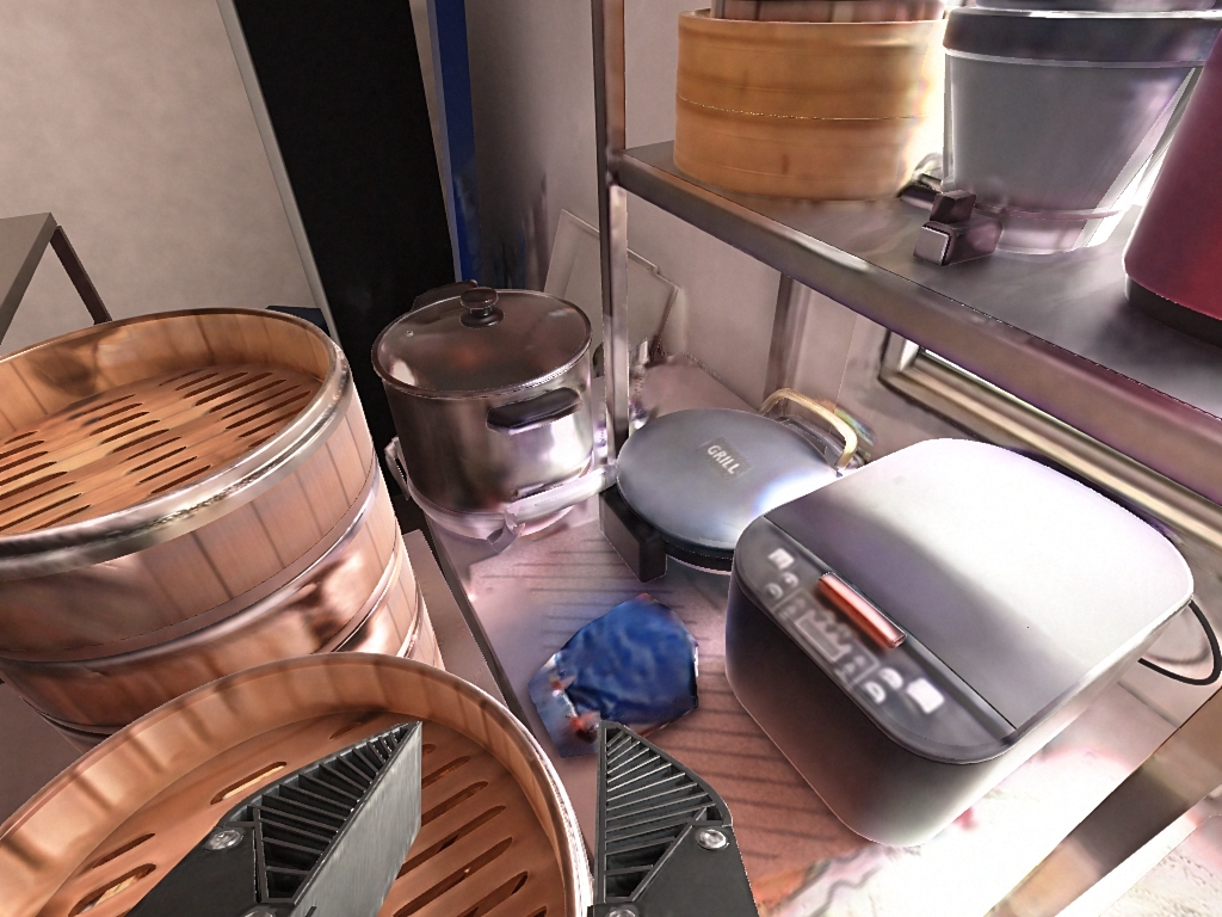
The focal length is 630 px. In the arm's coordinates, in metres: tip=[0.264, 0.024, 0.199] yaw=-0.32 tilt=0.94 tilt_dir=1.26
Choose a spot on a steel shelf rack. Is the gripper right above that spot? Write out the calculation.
Steel shelf rack: pixel (1116, 352)
Spot straight below the gripper: (563, 916)
Error right in the picture ≈ 0.277 m
Error up in the picture ≈ 0.210 m
Picture right, in the arm's axes = (cos(yaw), sin(yaw)) = (cos(-0.32), sin(-0.32)) = (0.949, -0.315)
Picture up, in the arm's axes = (-sin(yaw), cos(yaw)) = (0.315, 0.949)
Move = error right * picture right + error up * picture up = 0.277 * (0.949, -0.315) + 0.210 * (0.315, 0.949) = (0.329, 0.112) m
Target = tip + move = (0.264, 0.024) + (0.329, 0.112) = (0.593, 0.136) m
Length of the move = sqrt(0.329^2 + 0.112^2) = 0.348 m
Lined up (within 0.02 m)? 0.348 >= 0.02, so no
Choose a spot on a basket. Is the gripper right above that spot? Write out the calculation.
Basket: pixel (208, 477)
Spot straight below the gripper: (563, 916)
Error right in the picture ≈ -0.147 m
Error up in the picture ≈ 0.124 m
Picture right, in the arm's axes = (cos(yaw), sin(yaw)) = (cos(-0.32), sin(-0.32)) = (0.949, -0.315)
Picture up, in the arm's axes = (-sin(yaw), cos(yaw)) = (0.315, 0.949)
Move = error right * picture right + error up * picture up = -0.147 * (0.949, -0.315) + 0.124 * (0.315, 0.949) = (-0.100, 0.164) m
Target = tip + move = (0.264, 0.024) + (-0.100, 0.164) = (0.164, 0.188) m
Length of the move = sqrt((-0.100)^2 + 0.164^2) = 0.192 m
Lined up (within 0.02 m)? 0.192 >= 0.02, so no
